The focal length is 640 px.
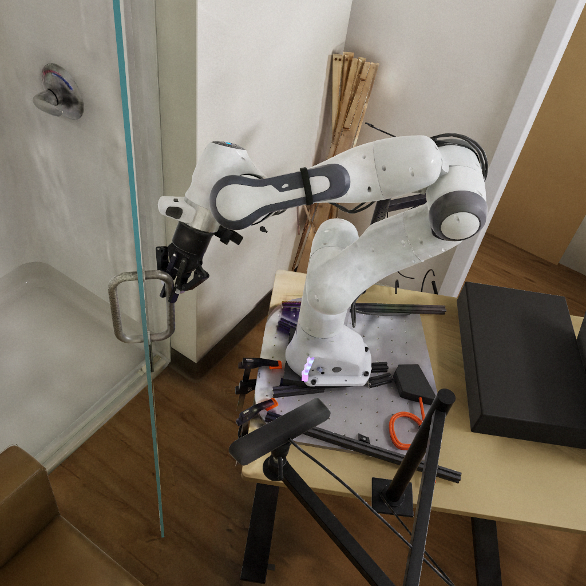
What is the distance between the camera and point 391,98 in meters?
2.24

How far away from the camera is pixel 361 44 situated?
218.3cm

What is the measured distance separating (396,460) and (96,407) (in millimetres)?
1312

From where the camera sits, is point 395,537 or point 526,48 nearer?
point 526,48

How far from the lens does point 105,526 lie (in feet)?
6.90

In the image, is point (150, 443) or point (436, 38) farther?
point (150, 443)

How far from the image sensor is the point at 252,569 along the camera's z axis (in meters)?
1.95

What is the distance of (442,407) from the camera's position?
3.811 feet

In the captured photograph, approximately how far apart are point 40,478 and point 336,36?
1.63m

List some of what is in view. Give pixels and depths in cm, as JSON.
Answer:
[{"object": "power brick", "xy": [412, 384], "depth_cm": 163.8}, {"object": "wooden slats", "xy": [348, 67], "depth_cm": 218.5}, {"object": "glass shower door", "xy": [132, 163], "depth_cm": 101.8}]

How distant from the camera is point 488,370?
164.2 centimetres

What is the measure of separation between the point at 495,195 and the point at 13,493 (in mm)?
1720

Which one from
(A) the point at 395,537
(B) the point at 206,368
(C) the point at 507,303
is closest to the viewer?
(C) the point at 507,303

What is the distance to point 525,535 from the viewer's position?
2.25 m

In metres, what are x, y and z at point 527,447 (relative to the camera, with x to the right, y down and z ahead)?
(0.592, 0.390, 1.600)

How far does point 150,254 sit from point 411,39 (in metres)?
1.13

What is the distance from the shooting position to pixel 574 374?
166.7 cm

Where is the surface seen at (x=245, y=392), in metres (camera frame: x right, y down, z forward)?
(-0.130, 0.272, 1.728)
